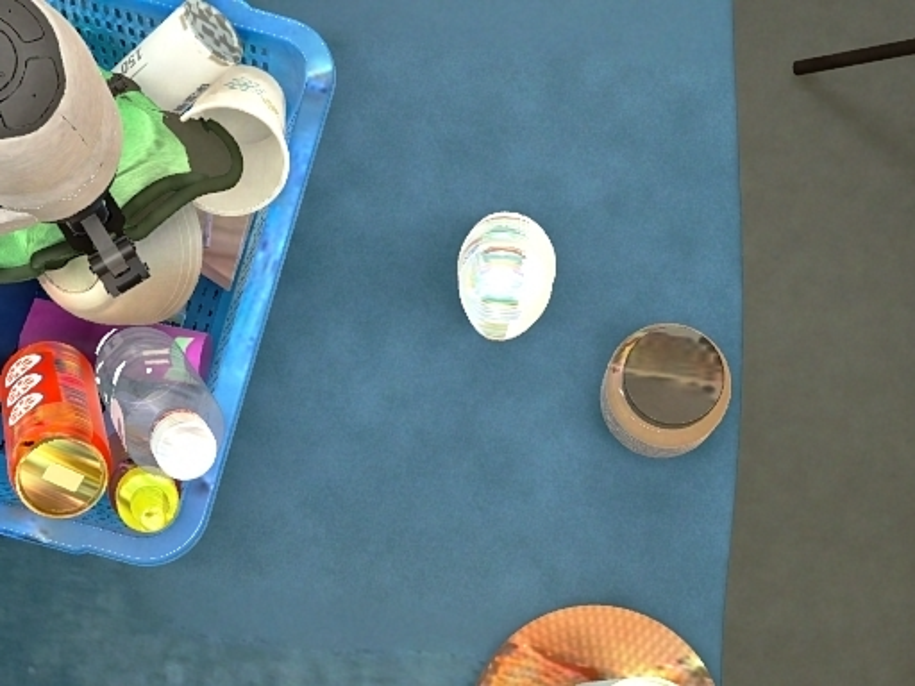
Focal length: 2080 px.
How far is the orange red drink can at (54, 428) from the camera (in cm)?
121.9
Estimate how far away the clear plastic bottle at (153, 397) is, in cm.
121.0
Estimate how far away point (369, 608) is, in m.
1.34
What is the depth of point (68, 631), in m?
1.34
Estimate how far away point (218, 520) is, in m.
1.35
